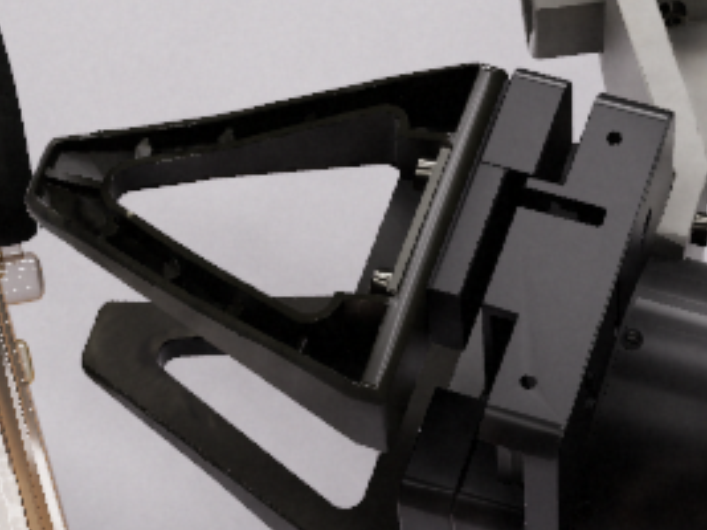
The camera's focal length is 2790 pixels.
### What depth would a depth sensor at the camera report for the black ring seen at (11, 178)? Use meters. Roughly is fine. Leave out the unit.
0.49

### What depth would a depth sensor at the camera report for the surface at (186, 168)? Use meters. Roughly is fine. Leave out the unit.
0.46

### What depth would a depth sensor at the camera report for the surface at (679, 14)? Use meters. Roughly is fine. Leave out the unit.
0.49

### What depth would a depth sensor at the camera report for the surface at (382, 372)? Use meters. Roughly is fine. Leave out the unit.
0.42

### What depth would a depth sensor at the camera report for the surface at (27, 218)? Use meters. Roughly is fine. Leave out the unit.
0.50

